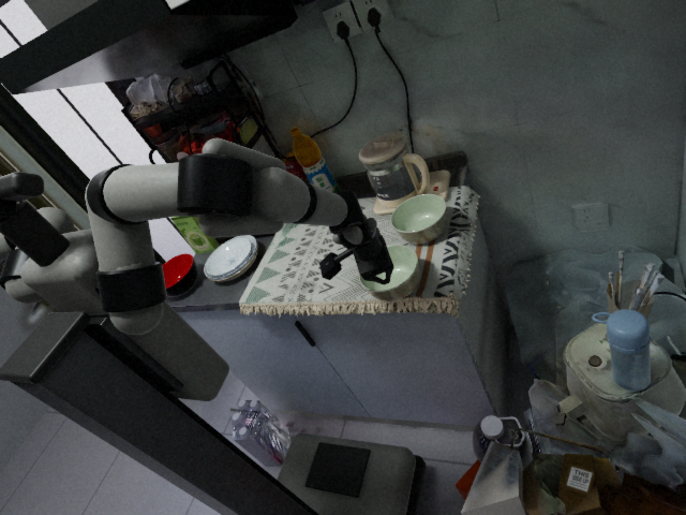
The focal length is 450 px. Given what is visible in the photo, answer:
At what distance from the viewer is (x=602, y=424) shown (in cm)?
106.7

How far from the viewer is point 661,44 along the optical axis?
3.354 feet

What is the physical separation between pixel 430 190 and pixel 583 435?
0.73 meters

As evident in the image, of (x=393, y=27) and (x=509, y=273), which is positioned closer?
(x=393, y=27)

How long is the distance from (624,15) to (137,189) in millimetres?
1079

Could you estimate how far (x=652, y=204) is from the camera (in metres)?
1.30

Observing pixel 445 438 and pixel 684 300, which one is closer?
pixel 684 300

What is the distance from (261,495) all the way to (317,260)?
2.036 ft

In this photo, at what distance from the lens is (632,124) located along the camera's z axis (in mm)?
1163

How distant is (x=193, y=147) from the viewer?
1429mm

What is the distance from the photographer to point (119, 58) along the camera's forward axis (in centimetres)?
103.2

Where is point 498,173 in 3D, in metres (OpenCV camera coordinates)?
(0.470, -0.253, 1.365)

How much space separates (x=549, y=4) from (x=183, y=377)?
1.13 metres

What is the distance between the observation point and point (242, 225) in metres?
0.55

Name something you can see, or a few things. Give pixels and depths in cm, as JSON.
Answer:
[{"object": "plastic bag", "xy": [152, 97], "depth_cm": 138.9}, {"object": "pale green bowl", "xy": [417, 212], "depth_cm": 124.4}, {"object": "small white deep plate", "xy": [232, 262], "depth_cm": 147.9}]

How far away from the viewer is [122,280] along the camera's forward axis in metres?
0.68

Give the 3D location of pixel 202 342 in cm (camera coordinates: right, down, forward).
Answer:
(-28.7, 17.3, 92.2)

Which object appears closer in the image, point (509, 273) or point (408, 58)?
point (408, 58)
